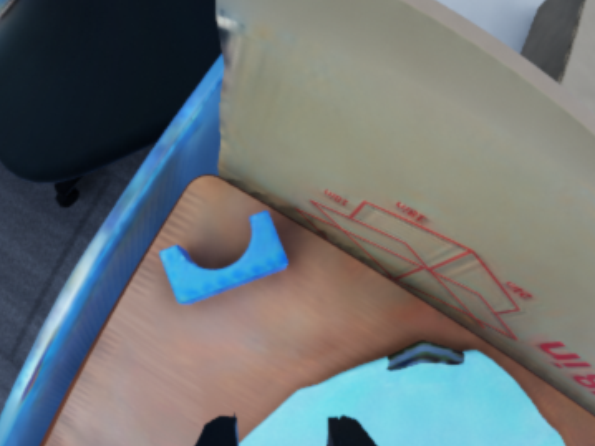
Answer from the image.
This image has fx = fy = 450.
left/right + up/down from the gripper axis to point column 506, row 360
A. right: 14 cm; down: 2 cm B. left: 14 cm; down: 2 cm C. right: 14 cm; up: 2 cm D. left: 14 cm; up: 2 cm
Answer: A
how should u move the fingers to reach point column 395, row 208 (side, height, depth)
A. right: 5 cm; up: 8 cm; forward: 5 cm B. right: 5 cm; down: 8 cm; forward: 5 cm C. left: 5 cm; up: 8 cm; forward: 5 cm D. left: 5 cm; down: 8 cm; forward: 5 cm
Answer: A
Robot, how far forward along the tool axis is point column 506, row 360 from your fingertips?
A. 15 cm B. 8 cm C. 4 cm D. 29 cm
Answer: B
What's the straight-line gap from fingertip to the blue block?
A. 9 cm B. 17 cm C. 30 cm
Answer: A
